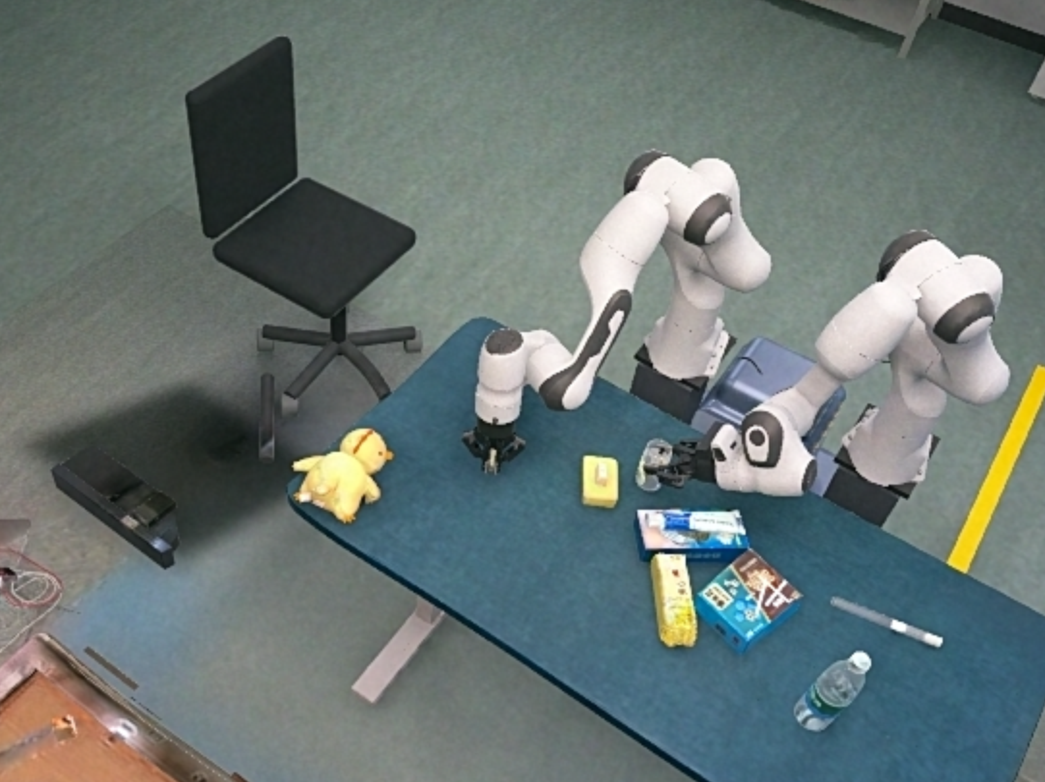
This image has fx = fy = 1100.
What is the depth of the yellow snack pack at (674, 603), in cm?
220.0
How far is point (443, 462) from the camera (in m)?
2.356
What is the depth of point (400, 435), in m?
2.399
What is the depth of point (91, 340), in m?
3.554
